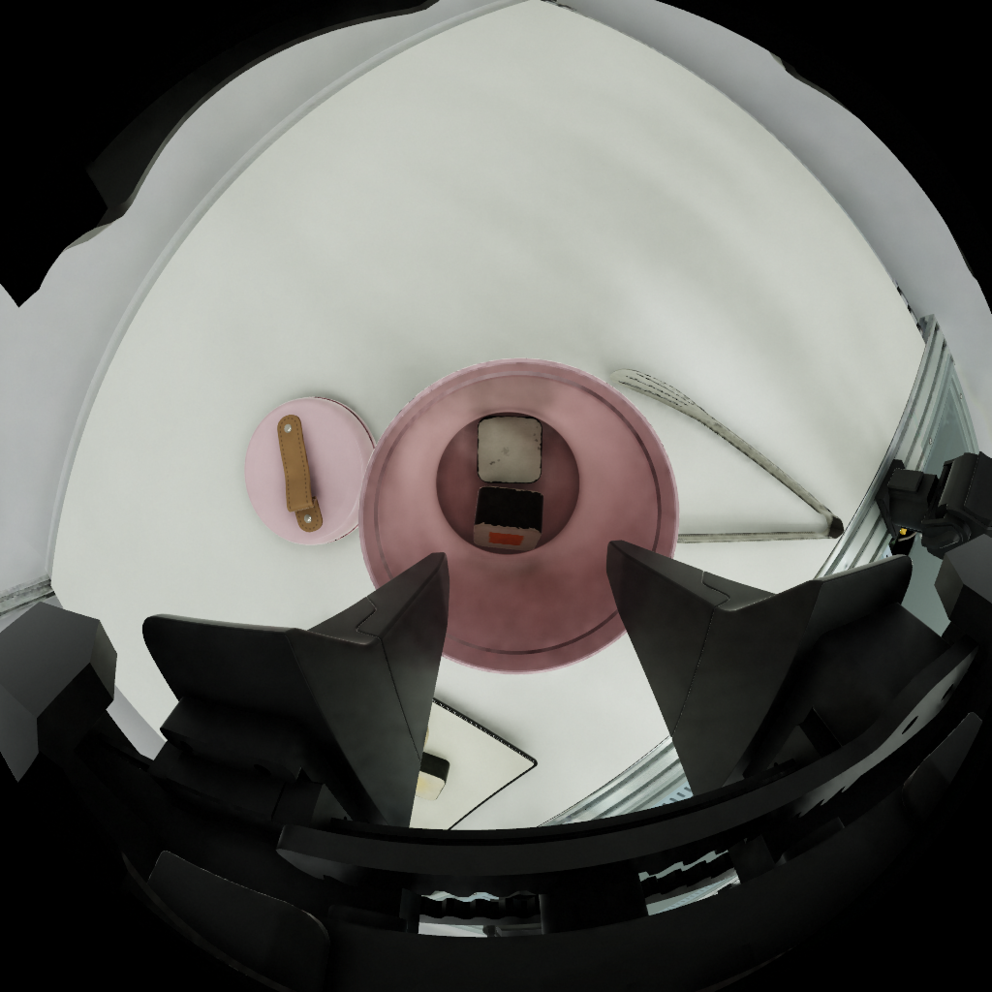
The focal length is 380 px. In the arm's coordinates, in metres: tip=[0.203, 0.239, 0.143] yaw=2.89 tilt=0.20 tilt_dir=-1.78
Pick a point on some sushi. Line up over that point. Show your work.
Sushi: at (513, 447)
Spot straight below the gripper: (512, 506)
Error right in the image ≈ 0.004 m
Error up in the image ≈ 0.034 m
Image right, in the arm's axes = (cos(yaw), sin(yaw)) = (cos(2.89), sin(2.89)) = (-0.969, 0.249)
Image up, in the arm's axes = (-sin(yaw), cos(yaw)) = (-0.249, -0.969)
Move = error right × image right + error up × image up = 0.004 × (-0.969, 0.249) + 0.034 × (-0.249, -0.969) = (-0.012, -0.032) m
Target = tip + move = (0.203, 0.239) + (-0.012, -0.032) = (0.191, 0.207) m
Distance to move = √((-0.012)² + (-0.032)²) = 0.034 m
Lined up before moving (within 0.02 m)? 0.034 ≥ 0.02, so no
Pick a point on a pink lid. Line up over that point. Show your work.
Pink lid: at (288, 478)
Spot straight below the gripper: (512, 506)
Error right in the image ≈ -0.152 m
Error up in the image ≈ 0.025 m
Image right, in the arm's axes = (cos(yaw), sin(yaw)) = (cos(2.89), sin(2.89)) = (-0.969, 0.249)
Image up, in the arm's axes = (-sin(yaw), cos(yaw)) = (-0.249, -0.969)
Move = error right × image right + error up × image up = -0.152 × (-0.969, 0.249) + 0.025 × (-0.249, -0.969) = (0.141, -0.062) m
Target = tip + move = (0.203, 0.239) + (0.141, -0.062) = (0.344, 0.177) m
Distance to move = √(0.141² + (-0.062)²) = 0.154 m
Lined up before moving (within 0.02 m)? 0.154 ≥ 0.02, so no
